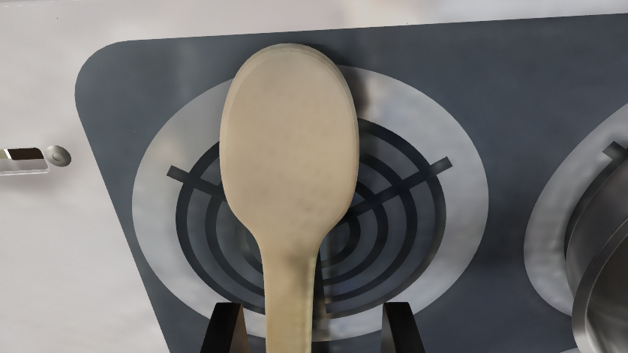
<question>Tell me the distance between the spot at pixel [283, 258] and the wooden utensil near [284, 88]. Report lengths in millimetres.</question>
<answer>around 56mm</answer>
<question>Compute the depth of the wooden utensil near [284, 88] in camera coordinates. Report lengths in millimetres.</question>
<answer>around 110mm</answer>
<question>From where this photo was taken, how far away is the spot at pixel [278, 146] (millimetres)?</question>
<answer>around 118mm</answer>
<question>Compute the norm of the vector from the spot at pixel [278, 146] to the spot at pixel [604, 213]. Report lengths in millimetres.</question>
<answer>around 98mm</answer>
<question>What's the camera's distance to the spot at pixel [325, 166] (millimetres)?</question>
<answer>around 121mm</answer>
